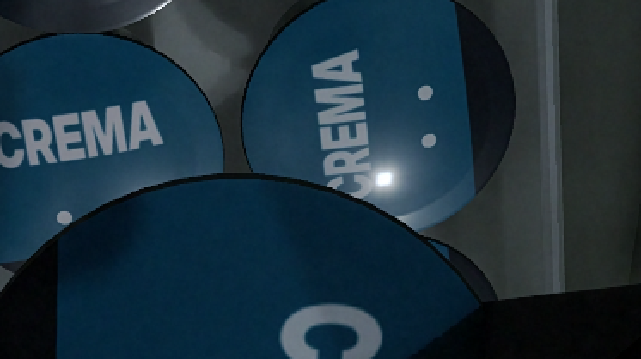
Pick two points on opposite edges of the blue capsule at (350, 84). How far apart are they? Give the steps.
True size ≈ 3.8 cm
Endpoints: (261, 52), (508, 141)
Size in pixels = √((508 − 261)² + (141 − 52)²) = 263 px
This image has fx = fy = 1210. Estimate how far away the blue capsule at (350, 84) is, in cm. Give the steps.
Depth = focal length × true size / size in pixels = 1210 × 3.8 / 263 = 17.5 cm
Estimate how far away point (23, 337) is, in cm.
8.0
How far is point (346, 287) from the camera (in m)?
0.079
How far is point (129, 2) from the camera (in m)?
0.157
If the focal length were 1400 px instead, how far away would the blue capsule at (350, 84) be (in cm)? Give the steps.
Depth = focal length × true size / size in pixels = 1400 × 3.8 / 263 = 20.2 cm
